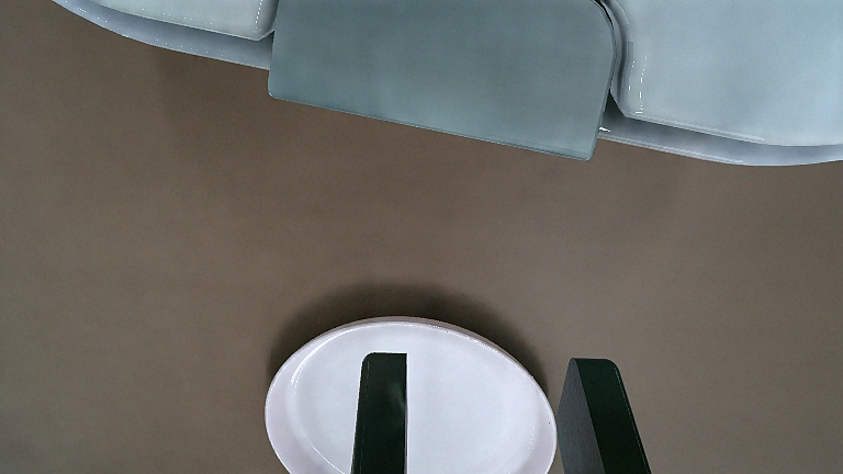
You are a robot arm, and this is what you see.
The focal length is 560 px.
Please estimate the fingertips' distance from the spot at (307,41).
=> 7.3 cm
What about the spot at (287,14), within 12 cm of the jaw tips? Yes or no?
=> yes
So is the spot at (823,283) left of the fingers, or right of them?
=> right
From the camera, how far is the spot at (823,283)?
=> 29.7 cm
